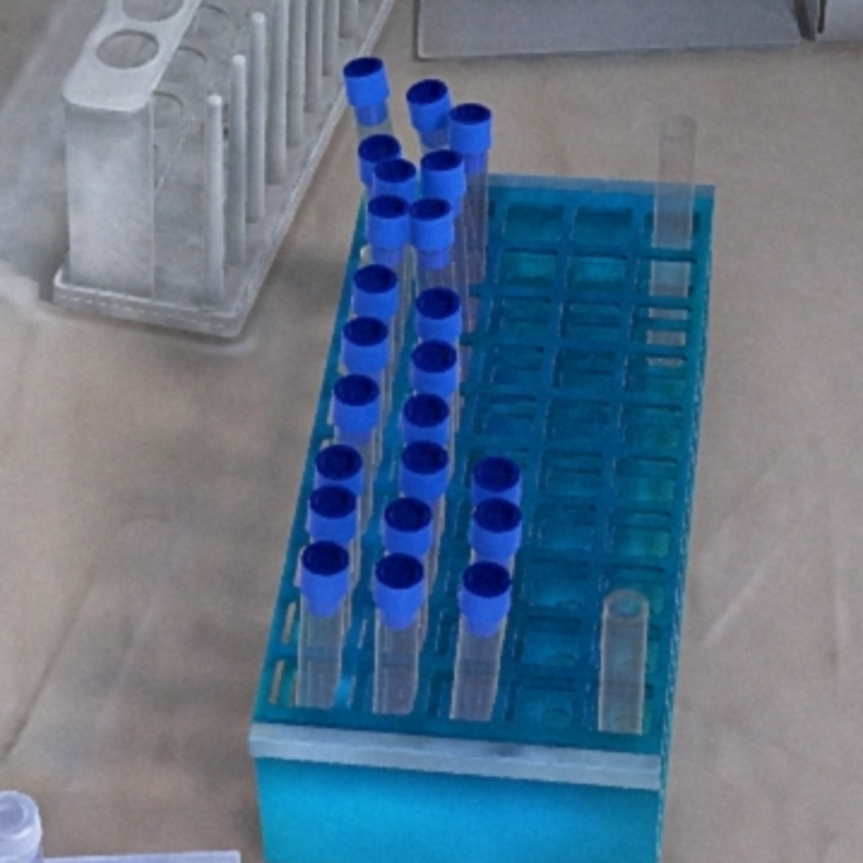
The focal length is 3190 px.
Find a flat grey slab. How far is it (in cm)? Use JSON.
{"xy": [530, 10], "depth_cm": 119.1}
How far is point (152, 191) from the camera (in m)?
1.051
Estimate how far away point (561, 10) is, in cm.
119.0
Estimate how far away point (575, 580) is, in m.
0.990
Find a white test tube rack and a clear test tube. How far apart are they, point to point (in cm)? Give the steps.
White test tube rack: at (135, 251), depth ≈ 107.4 cm
Clear test tube: at (669, 229), depth ≈ 100.4 cm
Gap in the image plane ≈ 17.0 cm
Depth gap = 107.4 − 100.4 = 7.0 cm
Distance = √(gap in the image plane² + depth gap²) = √(17.0² + 7.0²) = 18.4 cm
